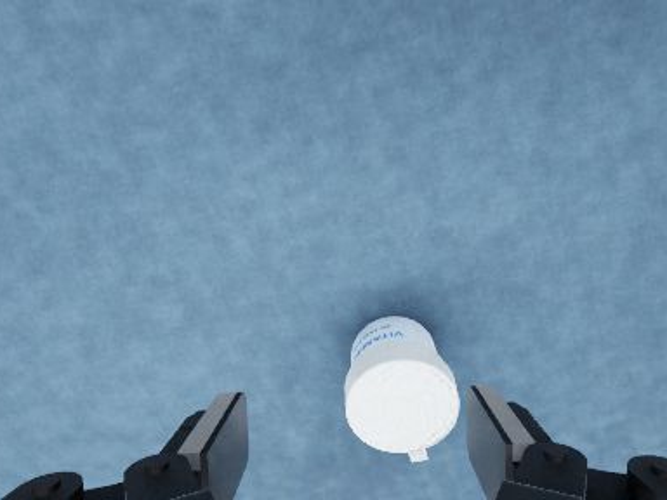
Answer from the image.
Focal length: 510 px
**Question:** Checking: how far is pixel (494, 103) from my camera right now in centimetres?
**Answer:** 24.1 centimetres.

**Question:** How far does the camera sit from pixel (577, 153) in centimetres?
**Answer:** 24.7 centimetres.

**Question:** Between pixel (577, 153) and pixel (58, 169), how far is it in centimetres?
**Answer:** 25.6 centimetres.

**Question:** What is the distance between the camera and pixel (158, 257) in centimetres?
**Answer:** 27.4 centimetres.

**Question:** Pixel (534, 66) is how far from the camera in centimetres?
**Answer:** 23.4 centimetres.

